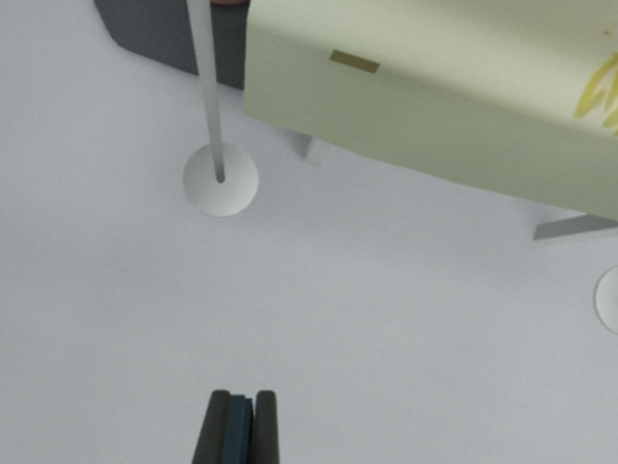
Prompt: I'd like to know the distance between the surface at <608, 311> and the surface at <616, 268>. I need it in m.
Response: I get 0.08 m.

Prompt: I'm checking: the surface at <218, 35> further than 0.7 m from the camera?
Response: Yes

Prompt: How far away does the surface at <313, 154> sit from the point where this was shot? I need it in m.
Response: Looks like 1.18 m.

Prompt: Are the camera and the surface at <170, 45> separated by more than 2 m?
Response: No

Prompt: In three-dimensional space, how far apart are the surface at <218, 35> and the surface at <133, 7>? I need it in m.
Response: ~0.16 m

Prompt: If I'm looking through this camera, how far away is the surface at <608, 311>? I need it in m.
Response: 1.31 m or so.

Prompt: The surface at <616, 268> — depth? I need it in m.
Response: Somewhere near 1.32 m.

